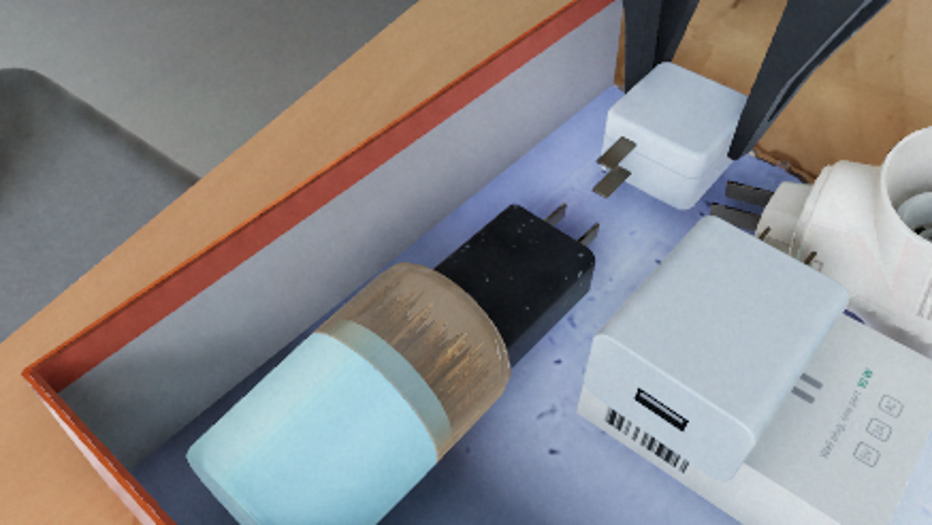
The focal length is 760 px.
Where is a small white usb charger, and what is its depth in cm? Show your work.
Pixel: (685, 107)
Edge pixels: (654, 197), (687, 70)
Span in the image = √((687 - 654)² + (197 - 70)²) = 131 px
Actual span ≈ 4.5 cm
Distance = focal length · actual span / span in the image = 760 · 4.5 / 131 = 26.1 cm
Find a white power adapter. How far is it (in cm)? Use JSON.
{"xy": [732, 353], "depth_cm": 15.9}
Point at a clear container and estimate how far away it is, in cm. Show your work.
Pixel: (306, 470)
Edge pixels: (251, 390), (379, 518)
Span in the image = √((379 - 251)² + (518 - 390)²) = 181 px
Actual span ≈ 3.9 cm
Distance = focal length · actual span / span in the image = 760 · 3.9 / 181 = 16.4 cm
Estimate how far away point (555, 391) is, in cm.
20.9
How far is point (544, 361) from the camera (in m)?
0.215
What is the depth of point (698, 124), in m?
0.238
